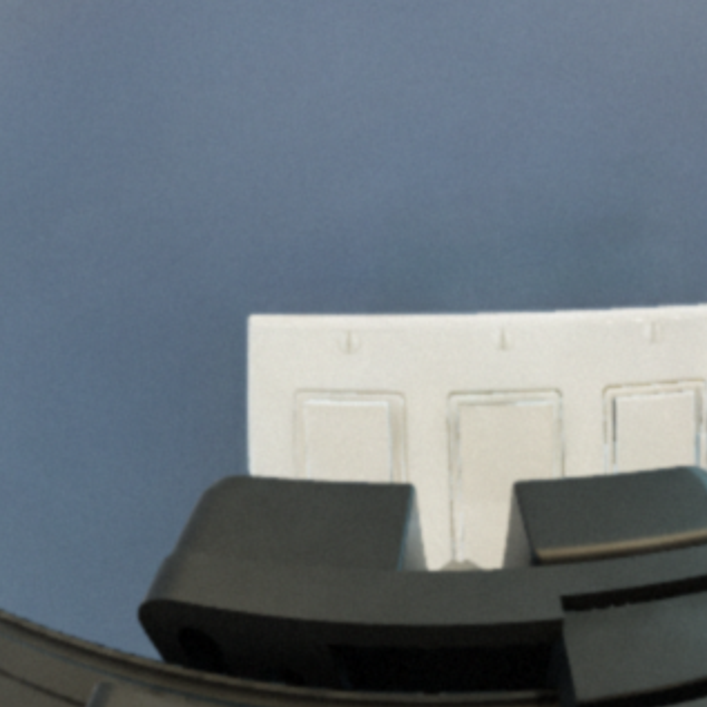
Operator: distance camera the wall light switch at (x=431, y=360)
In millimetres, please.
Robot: 166 mm
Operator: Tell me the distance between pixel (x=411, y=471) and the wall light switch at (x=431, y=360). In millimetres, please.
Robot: 34 mm
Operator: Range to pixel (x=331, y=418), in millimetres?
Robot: 168 mm
